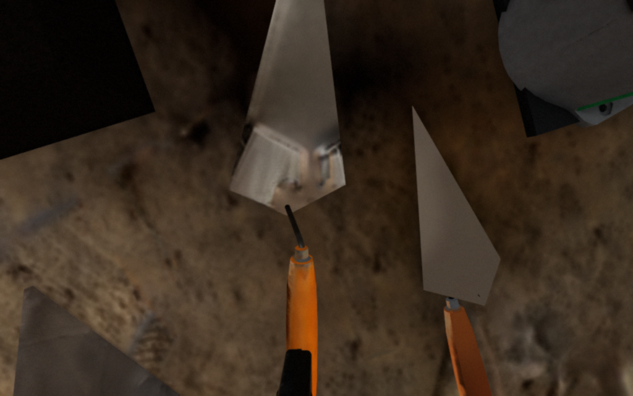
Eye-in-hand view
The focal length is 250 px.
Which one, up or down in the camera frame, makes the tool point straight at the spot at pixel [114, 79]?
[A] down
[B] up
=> [B]
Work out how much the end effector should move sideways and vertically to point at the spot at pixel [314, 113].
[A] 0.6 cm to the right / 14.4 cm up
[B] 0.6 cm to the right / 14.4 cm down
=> [A]
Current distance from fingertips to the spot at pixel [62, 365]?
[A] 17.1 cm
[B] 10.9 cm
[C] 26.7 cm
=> [C]
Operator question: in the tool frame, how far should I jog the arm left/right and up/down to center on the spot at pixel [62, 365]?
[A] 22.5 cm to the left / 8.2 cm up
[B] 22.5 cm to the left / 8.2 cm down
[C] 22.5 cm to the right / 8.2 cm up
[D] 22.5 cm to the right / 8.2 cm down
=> [B]
